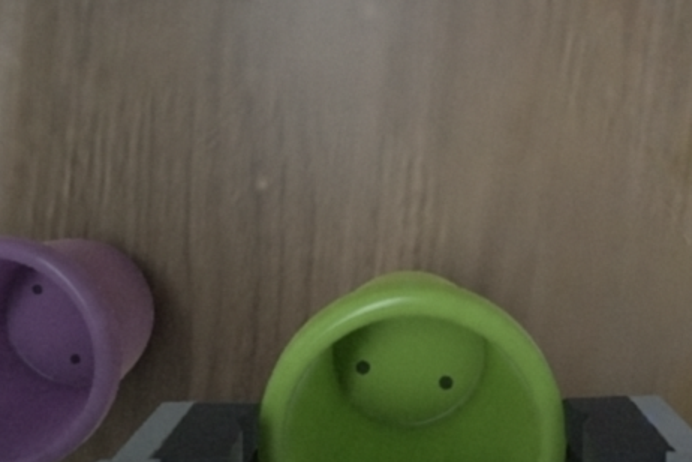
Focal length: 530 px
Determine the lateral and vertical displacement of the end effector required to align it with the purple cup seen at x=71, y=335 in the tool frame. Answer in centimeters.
Left 10.3 centimetres, down 1.3 centimetres.
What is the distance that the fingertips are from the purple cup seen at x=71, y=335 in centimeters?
12.9 centimetres.
